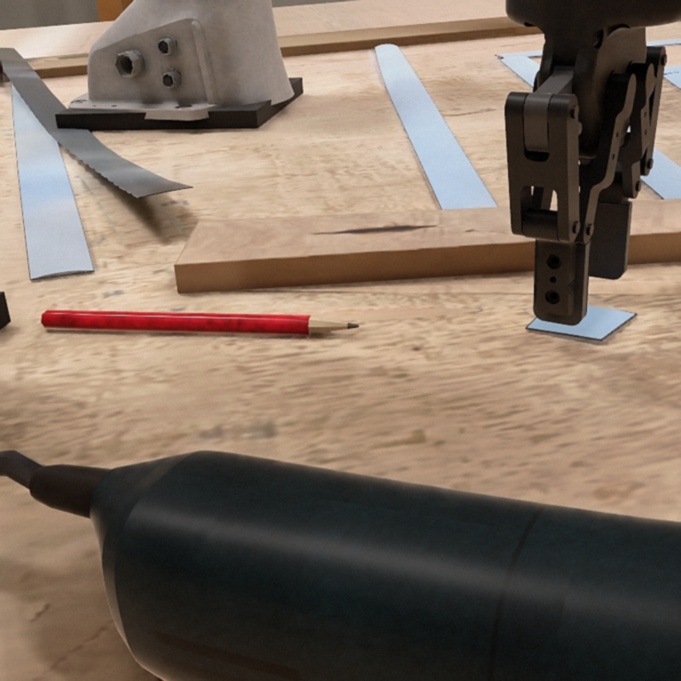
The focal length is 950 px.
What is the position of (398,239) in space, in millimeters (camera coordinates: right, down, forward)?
(32, -55, 516)

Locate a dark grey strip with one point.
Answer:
(45, 113)

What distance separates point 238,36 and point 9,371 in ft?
1.762

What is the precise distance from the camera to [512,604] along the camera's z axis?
18.7cm

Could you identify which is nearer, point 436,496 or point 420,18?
point 436,496

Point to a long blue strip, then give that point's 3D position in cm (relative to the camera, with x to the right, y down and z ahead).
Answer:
(444, 164), at (7.7, -13.1, 70.2)

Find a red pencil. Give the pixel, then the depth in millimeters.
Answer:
[154,324], 461 millimeters

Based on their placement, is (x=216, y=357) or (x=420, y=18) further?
(x=420, y=18)

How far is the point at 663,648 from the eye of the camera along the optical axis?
0.172m

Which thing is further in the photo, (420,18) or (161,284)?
(420,18)

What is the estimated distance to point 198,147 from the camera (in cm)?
82.5

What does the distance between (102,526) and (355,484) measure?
0.213 ft

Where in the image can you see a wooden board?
[229,265]

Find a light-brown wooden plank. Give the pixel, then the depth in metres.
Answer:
(426, 37), 1.306 metres

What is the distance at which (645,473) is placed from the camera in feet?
1.078

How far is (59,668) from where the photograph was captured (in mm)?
260

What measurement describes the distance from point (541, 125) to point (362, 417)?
131mm

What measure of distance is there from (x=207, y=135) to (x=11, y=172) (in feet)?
0.587

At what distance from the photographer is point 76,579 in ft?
0.968

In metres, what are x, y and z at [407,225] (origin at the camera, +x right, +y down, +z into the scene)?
(0.038, -0.065, 0.538)

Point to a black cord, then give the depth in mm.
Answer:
(13,461), 270 mm

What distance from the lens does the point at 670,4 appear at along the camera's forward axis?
354mm

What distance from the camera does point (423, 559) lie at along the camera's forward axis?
20.0 cm
